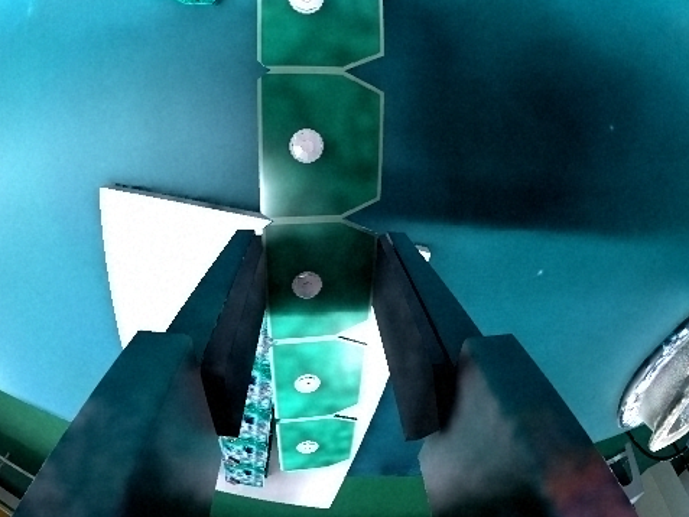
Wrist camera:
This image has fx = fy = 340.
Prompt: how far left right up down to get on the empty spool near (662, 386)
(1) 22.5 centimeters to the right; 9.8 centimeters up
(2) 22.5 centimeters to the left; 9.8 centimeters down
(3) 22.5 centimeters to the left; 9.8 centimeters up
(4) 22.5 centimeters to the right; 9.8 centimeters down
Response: 4

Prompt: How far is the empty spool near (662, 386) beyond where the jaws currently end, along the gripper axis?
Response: 0.6 centimeters.

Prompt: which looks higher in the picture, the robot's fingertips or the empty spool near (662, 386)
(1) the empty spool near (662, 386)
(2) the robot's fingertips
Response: 2

